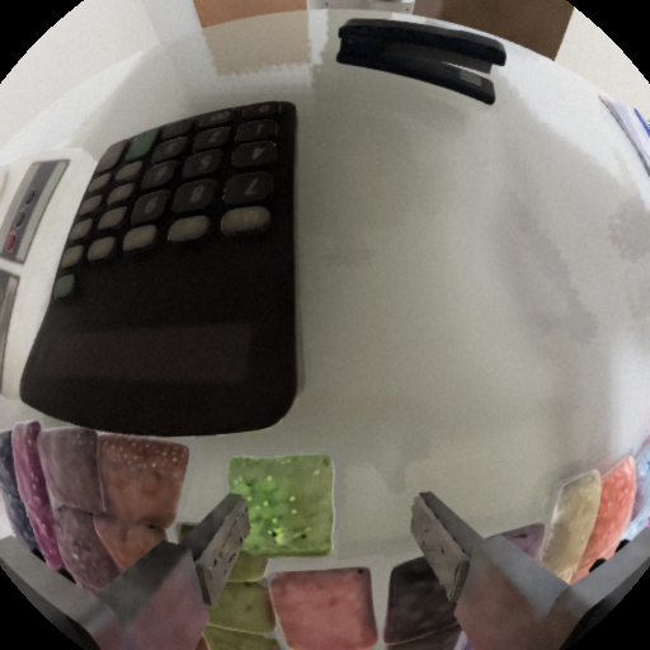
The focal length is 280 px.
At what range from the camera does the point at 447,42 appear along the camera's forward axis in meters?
0.091

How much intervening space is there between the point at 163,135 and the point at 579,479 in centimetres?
26.8

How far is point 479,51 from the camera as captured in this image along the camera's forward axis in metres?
0.087

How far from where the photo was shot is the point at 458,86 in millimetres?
119

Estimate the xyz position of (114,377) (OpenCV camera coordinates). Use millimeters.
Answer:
(-62, 15, 65)

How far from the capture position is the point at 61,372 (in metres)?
0.065

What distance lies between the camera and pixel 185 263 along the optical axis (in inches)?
3.28

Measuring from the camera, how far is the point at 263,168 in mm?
93

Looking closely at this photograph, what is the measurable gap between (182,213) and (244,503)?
0.102m

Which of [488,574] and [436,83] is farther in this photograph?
[436,83]

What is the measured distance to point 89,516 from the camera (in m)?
0.073

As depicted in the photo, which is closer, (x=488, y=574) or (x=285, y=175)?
(x=488, y=574)

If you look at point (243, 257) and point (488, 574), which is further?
point (243, 257)

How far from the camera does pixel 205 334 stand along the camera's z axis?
0.236ft

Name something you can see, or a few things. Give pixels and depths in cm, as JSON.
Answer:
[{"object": "green bead packet", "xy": [279, 500], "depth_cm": 8.2}, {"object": "black calculator", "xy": [215, 331], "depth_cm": 7.2}, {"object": "black stapler", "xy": [372, 41], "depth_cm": 10.7}]

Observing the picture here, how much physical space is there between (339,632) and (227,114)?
23.5 centimetres

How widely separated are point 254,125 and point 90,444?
0.155 m

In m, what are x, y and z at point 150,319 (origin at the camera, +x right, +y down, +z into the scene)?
(-0.054, -0.002, 0.075)
